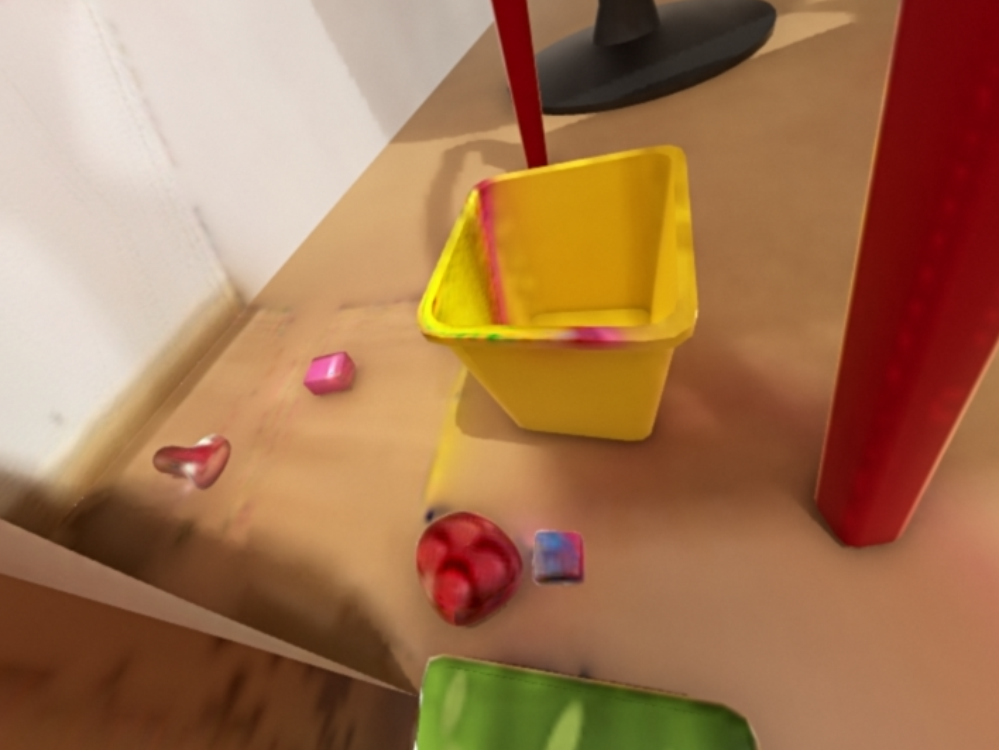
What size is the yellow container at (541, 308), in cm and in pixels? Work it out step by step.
Physical size ≈ 12.0 cm
Opposite edges: (417, 311), (696, 289)
Apparent size = √((696 − 417)² + (311 − 289)²) = 280 px
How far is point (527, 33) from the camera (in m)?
0.390
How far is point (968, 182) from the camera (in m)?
0.100
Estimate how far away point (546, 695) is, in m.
0.145
